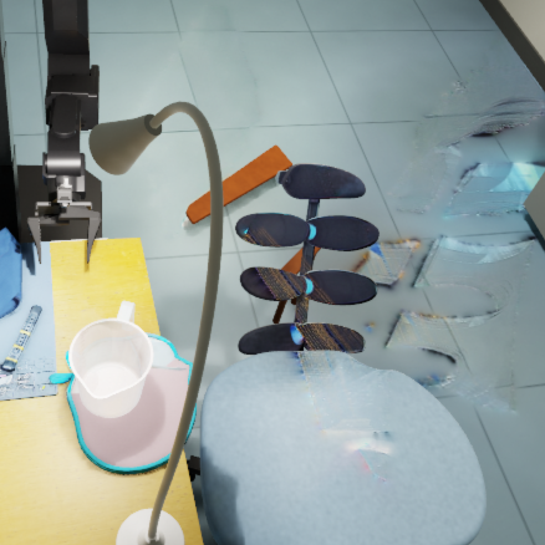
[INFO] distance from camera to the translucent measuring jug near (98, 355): 1.26 m
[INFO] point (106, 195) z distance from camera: 2.64 m
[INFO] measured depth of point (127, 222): 2.59 m
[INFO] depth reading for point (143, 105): 2.94 m
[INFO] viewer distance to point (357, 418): 1.80 m
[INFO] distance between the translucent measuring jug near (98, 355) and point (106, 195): 1.46 m
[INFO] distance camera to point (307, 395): 1.81 m
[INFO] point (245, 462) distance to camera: 1.69 m
